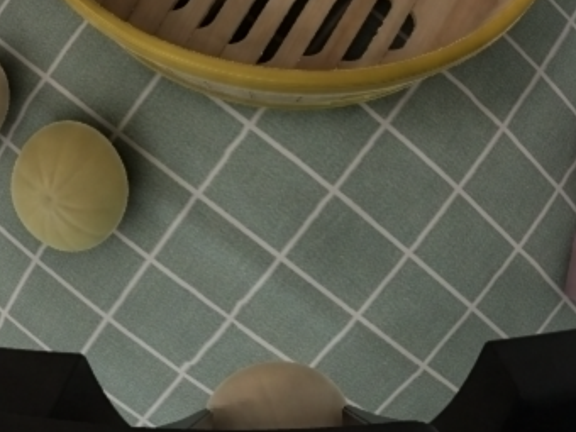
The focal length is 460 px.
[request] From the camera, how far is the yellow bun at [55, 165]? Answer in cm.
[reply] Somewhere near 16.2 cm.
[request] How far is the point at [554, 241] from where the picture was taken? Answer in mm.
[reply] Approximately 216 mm.
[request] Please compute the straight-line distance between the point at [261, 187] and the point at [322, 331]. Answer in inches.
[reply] Around 3.0 in.
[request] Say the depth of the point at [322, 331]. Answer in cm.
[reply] Around 21.6 cm.
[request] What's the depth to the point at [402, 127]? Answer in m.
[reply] 0.204 m or so.
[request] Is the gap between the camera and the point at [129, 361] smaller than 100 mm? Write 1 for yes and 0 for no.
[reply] 0
